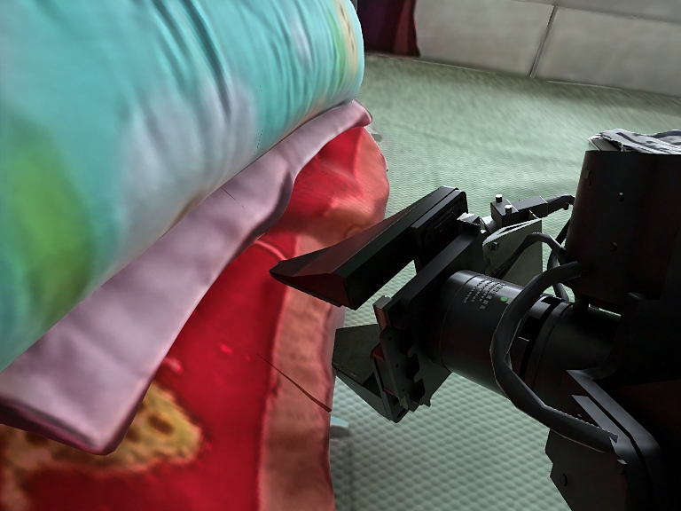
**Question:** Give me the depth of the point at x=150, y=98. In cm, please. A rough figure will do. Use a full sentence.
**Answer:** In camera coordinates, the point at x=150, y=98 has a depth of 15 centimeters.

**Question:** Which sits closer to the camera, the point at x=245, y=27 or the point at x=473, y=293, in this frame? Use a full sentence.
**Answer:** In the comparison between the point at x=245, y=27 and the point at x=473, y=293, the closer to the camera is the point at x=245, y=27.

**Question:** What is the distance between the camera and the point at x=609, y=499? In cm, please. A rough figure will do. Use a full sentence.
**Answer:** The distance between the lens and the point at x=609, y=499 is 13 centimeters.

**Question:** Is the point at x=604, y=169 nearer than 8 centimeters to the camera or not? Return a boolean.
**Answer:** False

**Question:** If I'm looking through this camera, how far away is the point at x=69, y=367? In cm, please. A rough figure will do. Use a full sentence.
**Answer:** The distance between the lens and the point at x=69, y=367 is 18 centimeters.

